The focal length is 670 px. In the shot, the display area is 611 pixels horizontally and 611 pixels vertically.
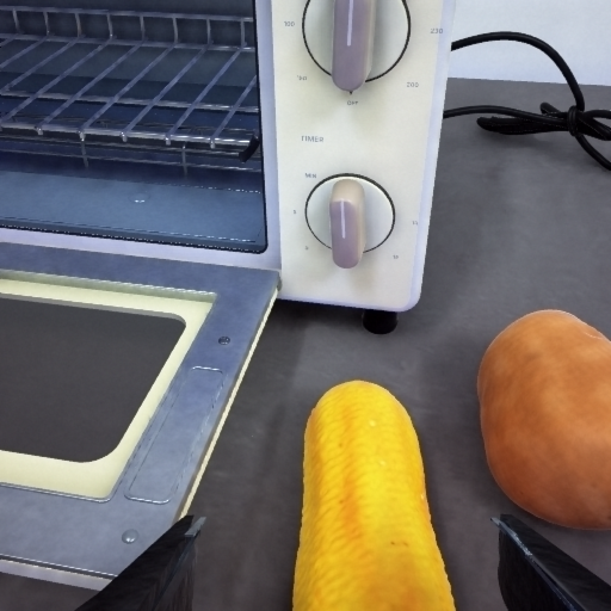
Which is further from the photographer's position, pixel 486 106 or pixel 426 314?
pixel 486 106

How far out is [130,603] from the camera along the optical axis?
12.4 centimetres

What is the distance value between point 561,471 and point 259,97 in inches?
7.18

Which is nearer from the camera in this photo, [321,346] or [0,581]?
[0,581]

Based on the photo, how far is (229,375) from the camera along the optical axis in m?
0.248

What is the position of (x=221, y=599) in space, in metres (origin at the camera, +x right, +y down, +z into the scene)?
(-0.029, 0.101, 0.230)

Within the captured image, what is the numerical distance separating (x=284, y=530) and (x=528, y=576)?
0.125m

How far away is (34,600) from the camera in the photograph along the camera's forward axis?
0.230 metres

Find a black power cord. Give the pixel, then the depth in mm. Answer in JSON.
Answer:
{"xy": [576, 123], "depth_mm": 471}

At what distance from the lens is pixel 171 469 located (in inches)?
8.29

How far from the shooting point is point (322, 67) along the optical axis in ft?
0.791

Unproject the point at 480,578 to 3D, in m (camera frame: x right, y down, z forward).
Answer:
(0.062, 0.096, 0.235)

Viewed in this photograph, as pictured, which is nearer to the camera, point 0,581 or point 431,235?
point 0,581

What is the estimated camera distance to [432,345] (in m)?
0.332

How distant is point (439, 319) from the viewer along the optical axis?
0.348 meters

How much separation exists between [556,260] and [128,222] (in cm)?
24.3

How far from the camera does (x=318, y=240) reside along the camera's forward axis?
29.0cm

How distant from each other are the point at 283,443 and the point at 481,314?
0.133m
